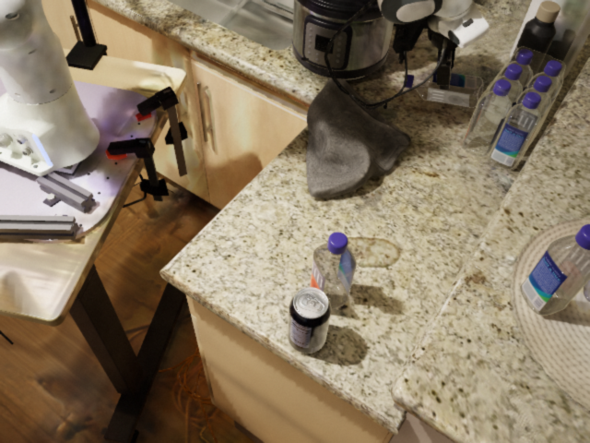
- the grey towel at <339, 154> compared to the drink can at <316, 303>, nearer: The drink can
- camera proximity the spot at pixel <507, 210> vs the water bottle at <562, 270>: The water bottle at <562, 270>
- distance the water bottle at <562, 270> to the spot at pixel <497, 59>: 84.7 centimetres
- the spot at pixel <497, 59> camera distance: 144.3 centimetres
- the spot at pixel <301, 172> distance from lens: 118.3 centimetres
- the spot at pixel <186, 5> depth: 190.9 centimetres
